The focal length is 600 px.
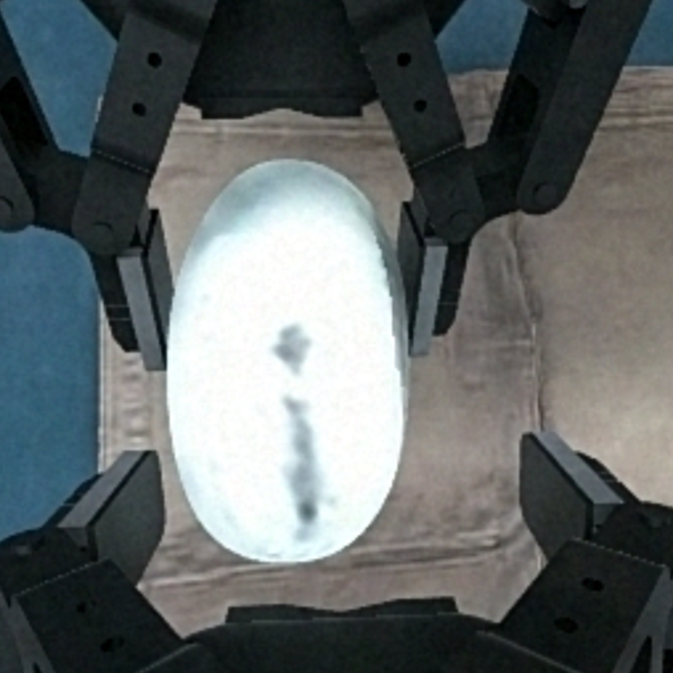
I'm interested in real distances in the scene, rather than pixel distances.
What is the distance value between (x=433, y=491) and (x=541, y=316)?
107mm

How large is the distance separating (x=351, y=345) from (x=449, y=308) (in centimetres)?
3.4

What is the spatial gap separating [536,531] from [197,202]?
248 mm

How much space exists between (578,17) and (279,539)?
0.12 meters

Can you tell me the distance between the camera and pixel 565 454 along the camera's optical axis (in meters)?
0.12

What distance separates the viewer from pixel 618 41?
0.11 meters

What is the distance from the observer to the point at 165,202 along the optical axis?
31.6 centimetres

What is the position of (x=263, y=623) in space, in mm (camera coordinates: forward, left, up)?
(77, 9, -37)

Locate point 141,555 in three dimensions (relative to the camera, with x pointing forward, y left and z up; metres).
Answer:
(0.126, 0.041, -0.046)

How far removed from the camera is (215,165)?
0.32m

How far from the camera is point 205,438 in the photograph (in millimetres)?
137

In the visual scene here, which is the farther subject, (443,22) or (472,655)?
(443,22)

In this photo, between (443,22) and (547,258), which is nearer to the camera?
(443,22)

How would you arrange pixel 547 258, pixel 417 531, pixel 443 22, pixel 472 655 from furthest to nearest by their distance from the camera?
pixel 547 258 > pixel 417 531 > pixel 443 22 > pixel 472 655

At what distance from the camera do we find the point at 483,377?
307 mm

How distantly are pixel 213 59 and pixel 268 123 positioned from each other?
0.23 m

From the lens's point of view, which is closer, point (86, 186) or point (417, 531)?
point (86, 186)

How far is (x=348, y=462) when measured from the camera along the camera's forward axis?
0.14m

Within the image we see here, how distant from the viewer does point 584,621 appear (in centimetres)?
6.6

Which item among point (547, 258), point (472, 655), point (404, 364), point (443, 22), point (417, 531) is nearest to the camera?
point (472, 655)

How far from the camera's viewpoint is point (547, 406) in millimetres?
307

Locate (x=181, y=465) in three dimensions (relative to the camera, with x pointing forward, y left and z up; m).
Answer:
(0.145, 0.037, -0.031)

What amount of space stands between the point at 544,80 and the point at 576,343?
0.714ft
